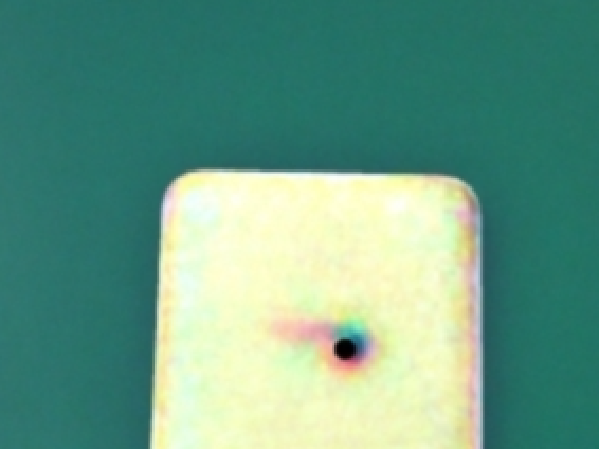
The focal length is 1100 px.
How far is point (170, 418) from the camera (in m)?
0.16
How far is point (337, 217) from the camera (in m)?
0.17
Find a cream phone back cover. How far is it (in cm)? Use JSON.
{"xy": [327, 335], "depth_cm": 16.6}
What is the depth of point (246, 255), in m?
0.17
